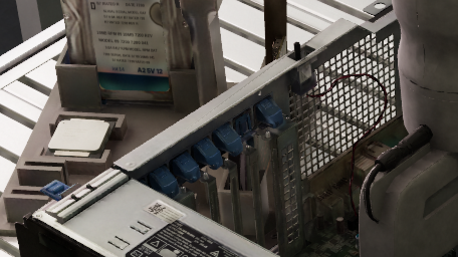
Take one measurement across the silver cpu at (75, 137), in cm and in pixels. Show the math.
Real size: about 4.4 cm
Opposite edges: (52, 136), (108, 139)
Apparent size = sqrt((108 - 52)^2 + (139 - 136)^2) = 56 px
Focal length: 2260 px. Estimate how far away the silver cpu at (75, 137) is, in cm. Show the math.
Depth = focal length * real size / apparent size = 2260 * 4.4 / 56 = 177.6 cm
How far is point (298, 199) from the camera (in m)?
1.605
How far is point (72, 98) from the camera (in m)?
1.822
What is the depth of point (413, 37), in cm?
142.1
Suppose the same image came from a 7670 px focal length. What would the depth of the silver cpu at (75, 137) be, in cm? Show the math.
Depth = focal length * real size / apparent size = 7670 * 4.4 / 56 = 602.6 cm
